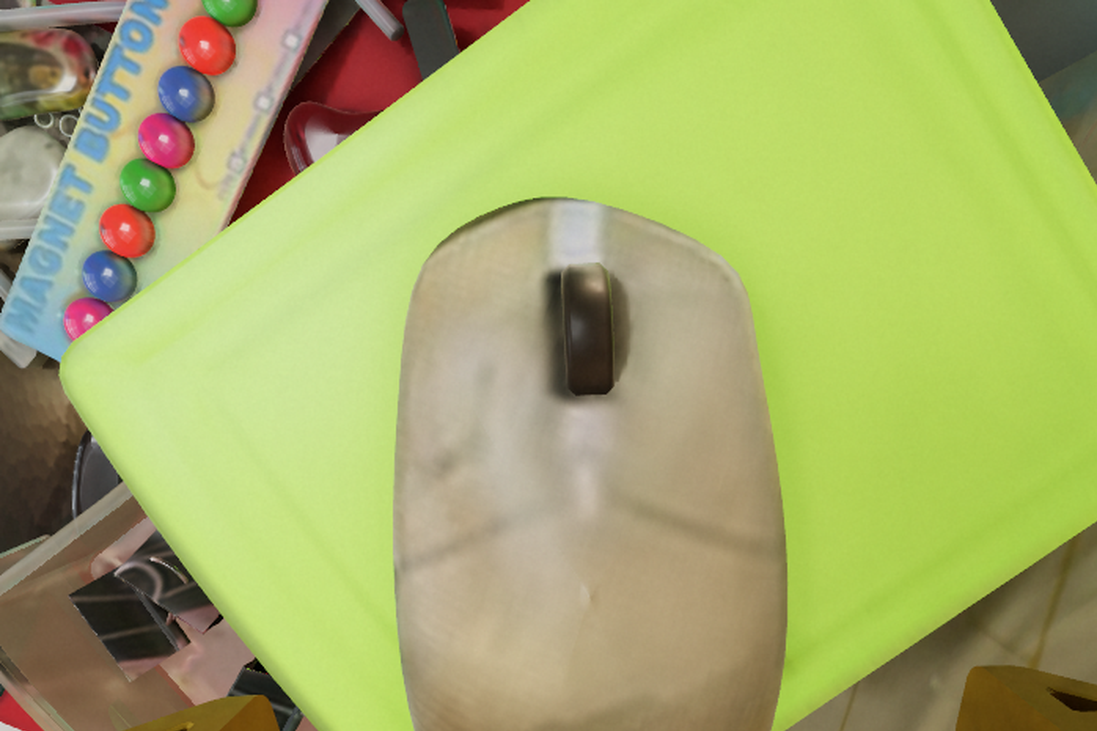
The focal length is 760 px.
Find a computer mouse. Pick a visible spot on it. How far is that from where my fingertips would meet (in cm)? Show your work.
Where the fingertips would meet: at (620, 704), depth ≈ 9.3 cm
Computer mouse: at (520, 593), depth ≈ 10.7 cm
Ahead = object depth − fingertip depth = 10.7 − 9.3 = 1.4 cm
Right of the fingertips ≈ -1.4 cm
Down from the fingertips ≈ -1.1 cm
Distance = √(ahead² + right² + down²) = √(1.4² + (-1.4)² + (-1.1)²) = 2.3 cm
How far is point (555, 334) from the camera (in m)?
0.111
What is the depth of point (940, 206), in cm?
13.7
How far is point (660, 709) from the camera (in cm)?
10.9
